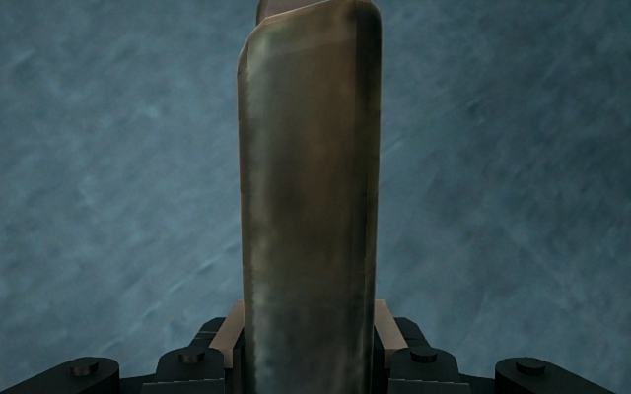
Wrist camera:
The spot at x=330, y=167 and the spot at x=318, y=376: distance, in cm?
4.2 cm
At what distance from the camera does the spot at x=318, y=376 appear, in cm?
11.8 cm
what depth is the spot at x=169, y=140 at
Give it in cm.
25.3 cm
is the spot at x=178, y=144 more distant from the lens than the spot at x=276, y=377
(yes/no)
Yes
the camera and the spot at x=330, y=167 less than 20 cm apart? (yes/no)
Yes
